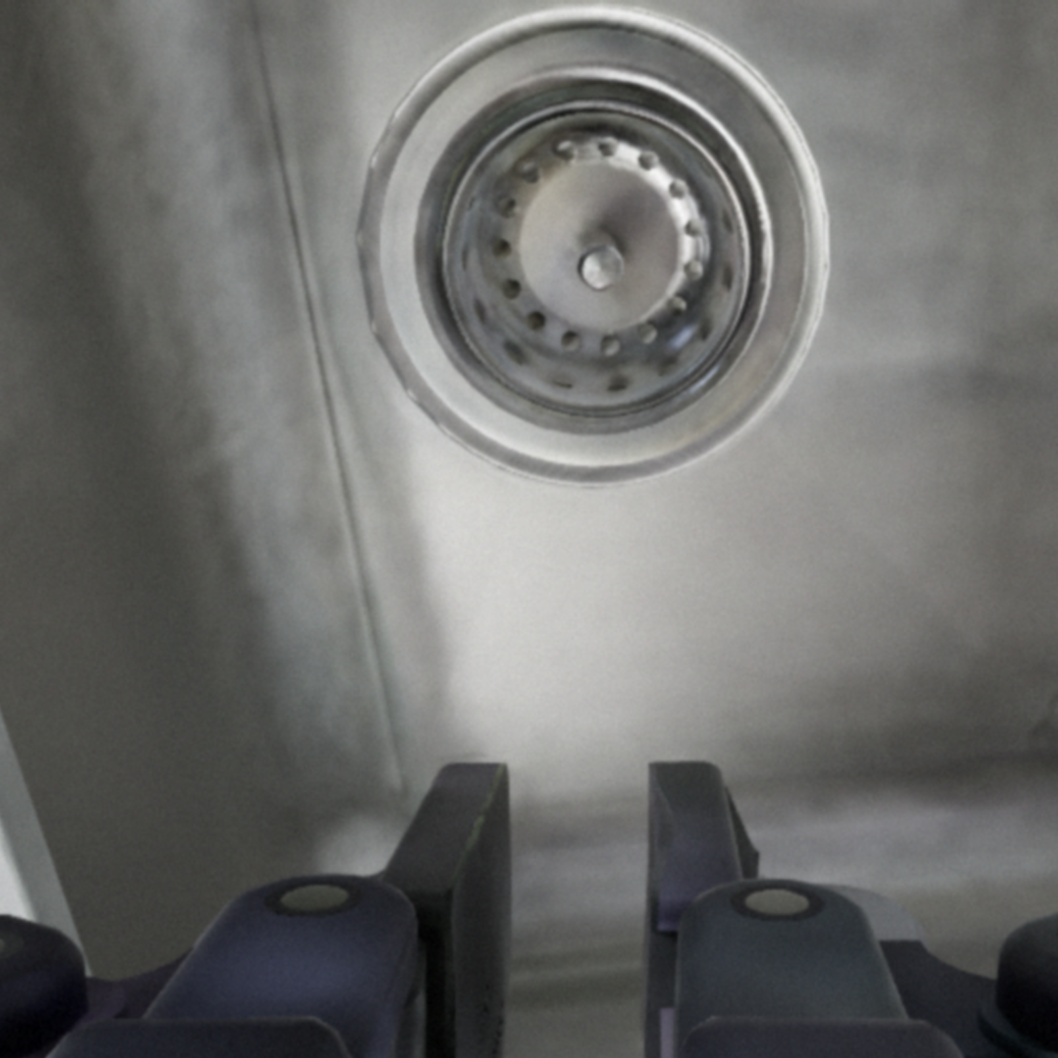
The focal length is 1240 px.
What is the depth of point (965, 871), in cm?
38.1
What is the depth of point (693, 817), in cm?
10.1
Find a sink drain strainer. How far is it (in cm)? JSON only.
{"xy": [593, 258], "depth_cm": 32.6}
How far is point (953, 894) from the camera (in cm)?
37.7
